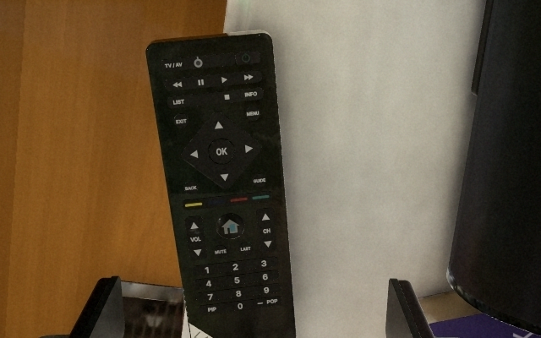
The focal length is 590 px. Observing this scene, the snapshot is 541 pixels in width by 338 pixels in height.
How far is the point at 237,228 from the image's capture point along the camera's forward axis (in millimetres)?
282

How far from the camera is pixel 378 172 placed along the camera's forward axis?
1.013 feet

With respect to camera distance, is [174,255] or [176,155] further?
[174,255]

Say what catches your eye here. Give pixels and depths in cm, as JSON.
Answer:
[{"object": "black remote control", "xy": [210, 188], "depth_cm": 27.4}]

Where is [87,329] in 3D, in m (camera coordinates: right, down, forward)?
(-0.049, 0.043, 0.159)

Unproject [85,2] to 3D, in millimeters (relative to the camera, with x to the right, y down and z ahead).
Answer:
(-271, -244, 864)

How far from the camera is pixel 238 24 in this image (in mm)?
278

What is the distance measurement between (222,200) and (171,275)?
80.1 centimetres

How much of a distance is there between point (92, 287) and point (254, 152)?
0.852 m

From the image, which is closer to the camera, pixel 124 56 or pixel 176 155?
pixel 176 155

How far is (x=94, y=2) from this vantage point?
0.865 meters

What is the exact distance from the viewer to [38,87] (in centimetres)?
90.0

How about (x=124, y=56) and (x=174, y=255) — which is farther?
(x=174, y=255)

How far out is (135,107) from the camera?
92.8cm

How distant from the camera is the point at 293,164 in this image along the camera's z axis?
302 millimetres

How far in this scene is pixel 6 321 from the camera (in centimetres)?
103.9

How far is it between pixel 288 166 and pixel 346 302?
9.0 cm

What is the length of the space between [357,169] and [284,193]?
0.049 m
